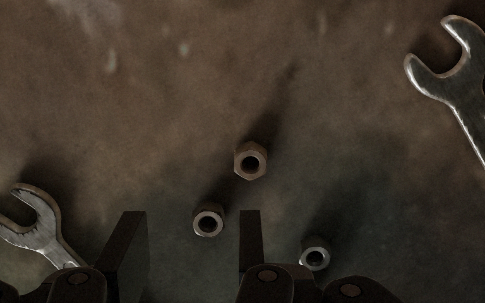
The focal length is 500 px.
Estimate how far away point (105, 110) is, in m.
0.220
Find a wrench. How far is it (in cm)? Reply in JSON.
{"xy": [45, 235], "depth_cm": 23.8}
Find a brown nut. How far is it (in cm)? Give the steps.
Pixel: (261, 156)
Edges: (250, 140), (250, 180)
Size in pixels = 180 - 140 = 40 px
Actual size ≈ 1.7 cm
Depth = focal length · actual size / size in pixels = 500 · 1.7 / 40 = 21.2 cm
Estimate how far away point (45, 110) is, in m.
0.220
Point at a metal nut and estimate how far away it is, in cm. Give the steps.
Pixel: (305, 245)
Edges: (311, 236), (317, 270)
Size in pixels = √((317 - 311)² + (270 - 236)²) = 35 px
Actual size ≈ 1.7 cm
Depth = focal length · actual size / size in pixels = 500 · 1.7 / 35 = 24.3 cm
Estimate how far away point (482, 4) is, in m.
0.202
